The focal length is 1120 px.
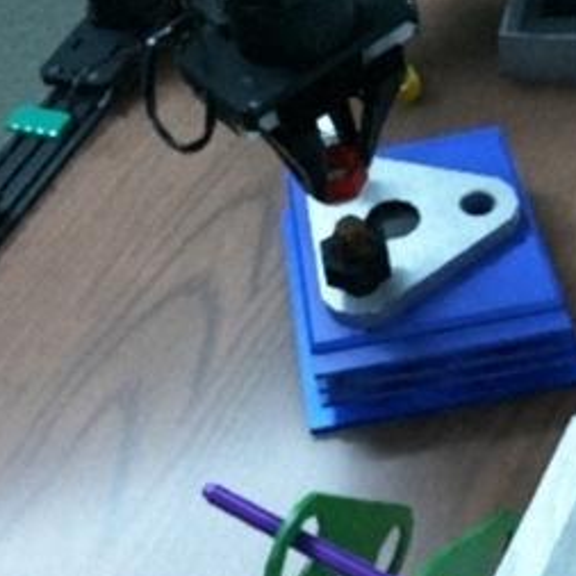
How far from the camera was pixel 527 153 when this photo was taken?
796mm

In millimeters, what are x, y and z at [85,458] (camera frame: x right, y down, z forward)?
(-123, 102, 691)

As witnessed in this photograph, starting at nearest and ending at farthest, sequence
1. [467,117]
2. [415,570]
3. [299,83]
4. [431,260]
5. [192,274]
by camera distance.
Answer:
1. [299,83]
2. [415,570]
3. [431,260]
4. [192,274]
5. [467,117]

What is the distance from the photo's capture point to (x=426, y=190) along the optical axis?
0.69m

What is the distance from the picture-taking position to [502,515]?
0.43m

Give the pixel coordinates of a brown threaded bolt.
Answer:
(344, 228)

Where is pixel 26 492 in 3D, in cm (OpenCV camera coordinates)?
(-15.6, 12.1, 68.3)

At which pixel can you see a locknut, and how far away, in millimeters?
[358,176], 574 millimeters

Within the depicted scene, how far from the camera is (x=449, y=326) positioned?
25.09 inches

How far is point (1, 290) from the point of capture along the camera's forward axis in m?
0.80

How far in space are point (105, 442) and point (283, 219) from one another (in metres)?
0.20

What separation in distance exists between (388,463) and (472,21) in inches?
16.56

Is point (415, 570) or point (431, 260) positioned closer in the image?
point (415, 570)

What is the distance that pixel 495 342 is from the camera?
630 millimetres

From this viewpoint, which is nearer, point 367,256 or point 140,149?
point 367,256

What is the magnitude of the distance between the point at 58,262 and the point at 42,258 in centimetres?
1.5

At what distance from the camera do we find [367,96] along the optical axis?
53.4cm

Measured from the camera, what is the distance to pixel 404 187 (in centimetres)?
69.1

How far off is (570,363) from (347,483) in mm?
145
